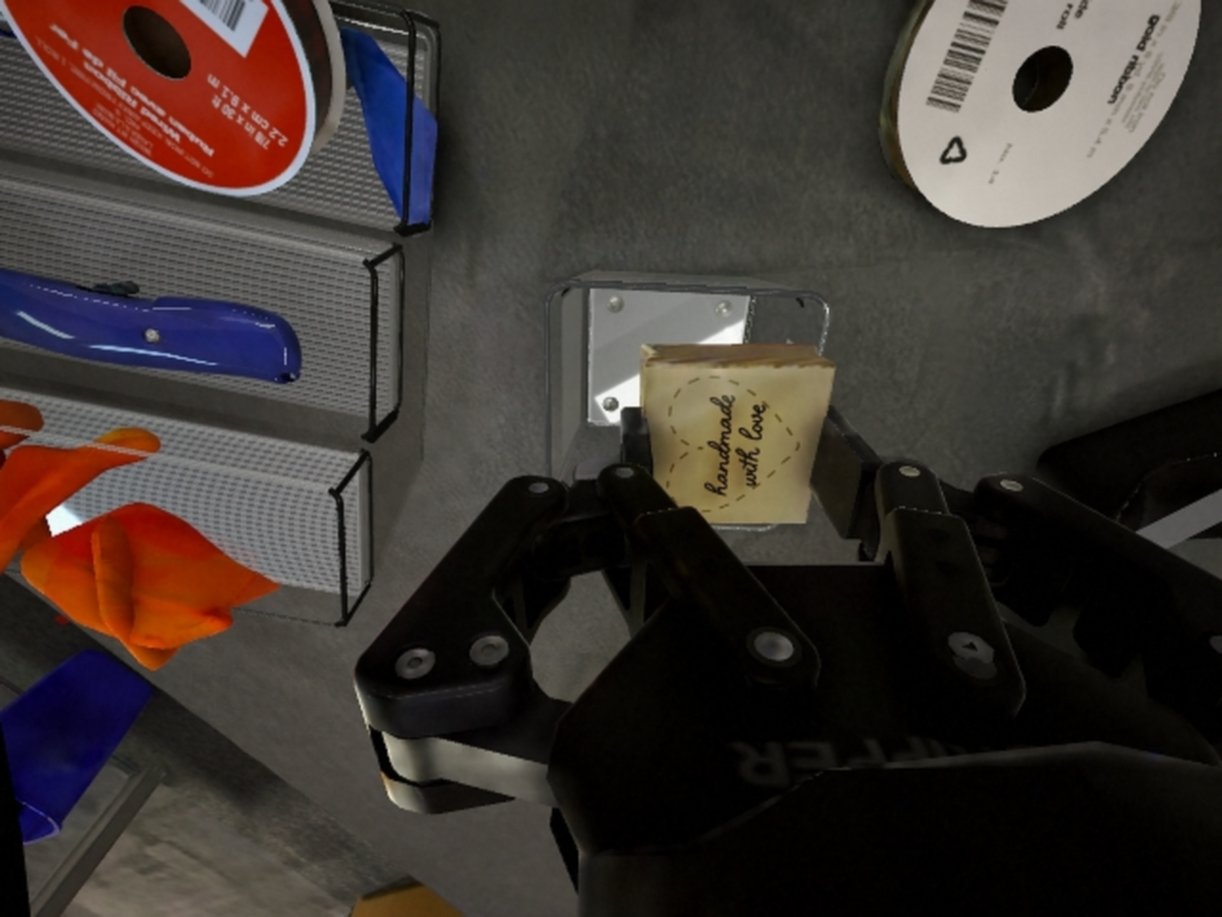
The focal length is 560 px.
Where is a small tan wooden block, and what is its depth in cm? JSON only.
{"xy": [745, 461], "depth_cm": 16.1}
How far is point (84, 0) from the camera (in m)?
0.177
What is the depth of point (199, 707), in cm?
43.0
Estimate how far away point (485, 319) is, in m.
0.277
